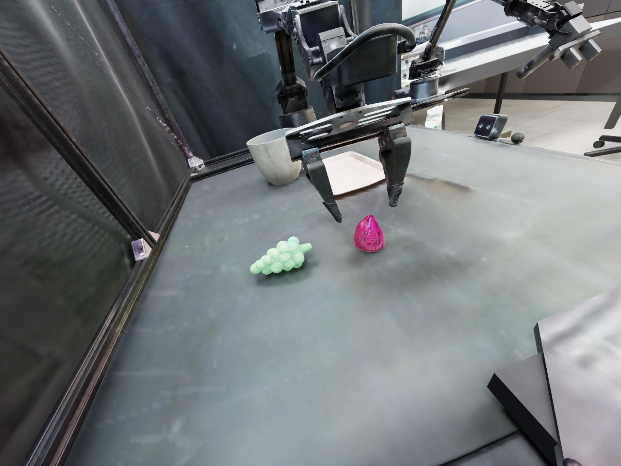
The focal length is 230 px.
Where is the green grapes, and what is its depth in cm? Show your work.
Position in the image: (286, 251)
Endpoints: (250, 270), (311, 245)
Span in pixels = sqrt((311 - 250)^2 + (270 - 245)^2) = 66 px
Actual span: about 8.8 cm
Depth = focal length * actual span / span in pixels = 230 * 8.8 / 66 = 30.7 cm
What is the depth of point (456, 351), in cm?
18.8
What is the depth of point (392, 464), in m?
0.143
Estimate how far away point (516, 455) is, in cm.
13.8
